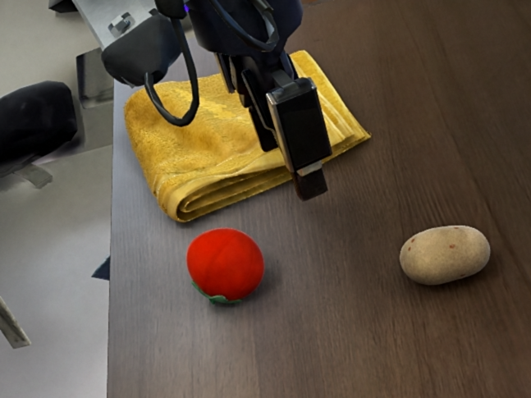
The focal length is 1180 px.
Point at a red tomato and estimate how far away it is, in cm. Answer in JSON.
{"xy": [210, 265], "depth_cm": 82.6}
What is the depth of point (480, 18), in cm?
108.1
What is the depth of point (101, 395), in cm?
185.2
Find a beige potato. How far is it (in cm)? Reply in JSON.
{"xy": [427, 251], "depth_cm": 80.7}
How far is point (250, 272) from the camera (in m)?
0.839
